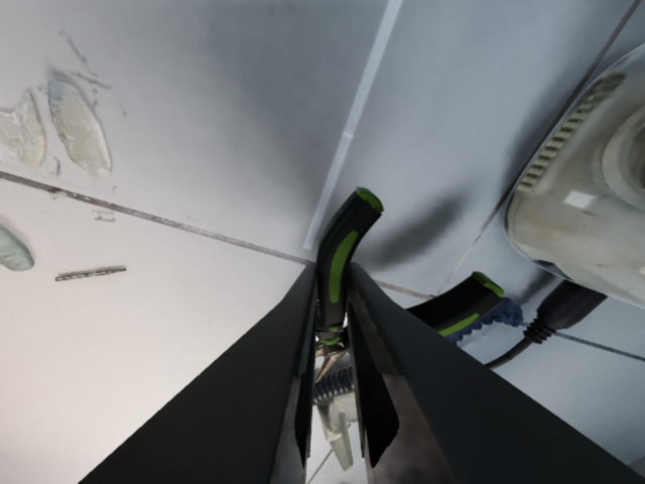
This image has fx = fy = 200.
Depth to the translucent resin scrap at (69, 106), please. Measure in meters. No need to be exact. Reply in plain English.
About 0.08 m from the camera.
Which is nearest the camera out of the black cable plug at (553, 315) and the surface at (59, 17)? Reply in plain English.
That's the surface at (59, 17).
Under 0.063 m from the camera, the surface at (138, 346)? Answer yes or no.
No.
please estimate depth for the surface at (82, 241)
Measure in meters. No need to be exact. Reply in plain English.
Maybe 0.11 m.
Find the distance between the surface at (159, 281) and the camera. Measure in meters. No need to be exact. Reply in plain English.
0.12 m from the camera.
